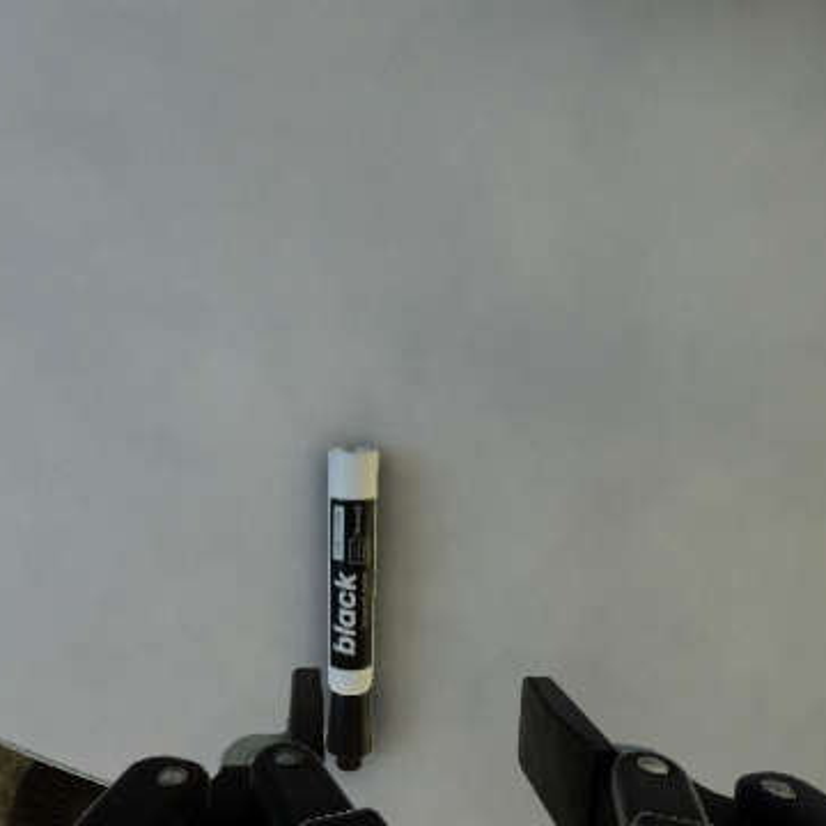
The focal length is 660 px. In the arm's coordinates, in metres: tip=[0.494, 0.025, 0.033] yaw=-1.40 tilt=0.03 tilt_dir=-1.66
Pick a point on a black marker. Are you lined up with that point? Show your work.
Black marker: pixel (359, 616)
Going straight down, the gripper lands at: (369, 592)
Offset right in the image ≈ -0.004 m
Offset up in the image ≈ -0.009 m
Image right, in the arm's axes = (cos(yaw), sin(yaw)) = (cos(-1.40), sin(-1.40)) = (0.170, -0.985)
Image up, in the arm's axes = (-sin(yaw), cos(yaw)) = (0.985, 0.170)
Move = offset right · image right + offset up · image up = -0.004 · (0.170, -0.985) + (-0.009) · (0.985, 0.170) = (-0.010, 0.002) m
Target = tip + move = (0.494, 0.025) + (-0.010, 0.002) = (0.484, 0.027) m
Length of the move = √((-0.010)² + 0.002²) = 0.010 m
Lined up (within 0.02 m)? 0.010 < 0.02, so yes
